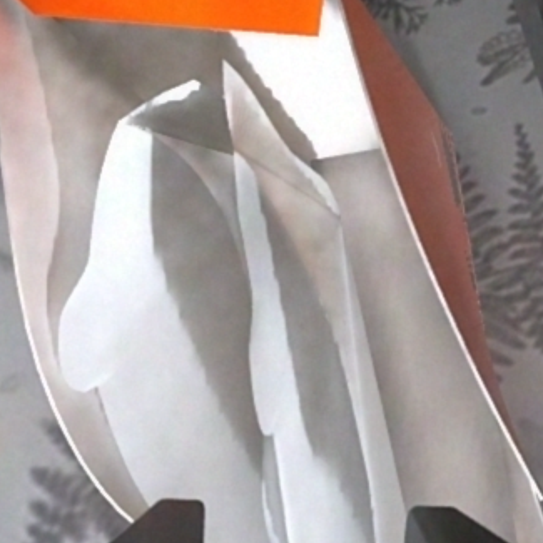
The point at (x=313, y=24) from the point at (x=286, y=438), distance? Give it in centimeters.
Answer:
6.7 centimeters or so.
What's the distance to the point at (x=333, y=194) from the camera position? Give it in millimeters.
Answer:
Maybe 291 millimeters.
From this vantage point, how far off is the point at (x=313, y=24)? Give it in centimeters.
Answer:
16.9 centimeters, roughly.
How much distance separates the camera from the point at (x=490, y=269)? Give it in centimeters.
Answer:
It's about 29.0 centimeters away.
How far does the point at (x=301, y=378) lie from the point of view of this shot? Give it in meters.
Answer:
Somewhere near 0.213 meters.
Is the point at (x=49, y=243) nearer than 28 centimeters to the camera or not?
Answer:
Yes.
